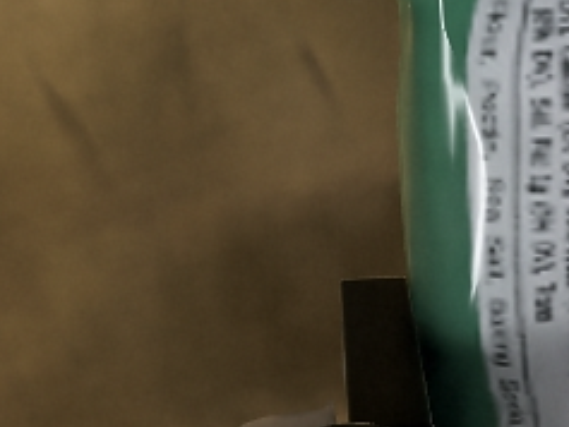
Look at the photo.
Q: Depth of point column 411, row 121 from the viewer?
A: 14.6 cm
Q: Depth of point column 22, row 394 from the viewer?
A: 21.7 cm
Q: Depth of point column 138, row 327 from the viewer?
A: 21.4 cm
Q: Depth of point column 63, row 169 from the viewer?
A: 20.7 cm
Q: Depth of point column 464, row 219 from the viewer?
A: 14.2 cm
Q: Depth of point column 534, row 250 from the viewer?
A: 13.9 cm
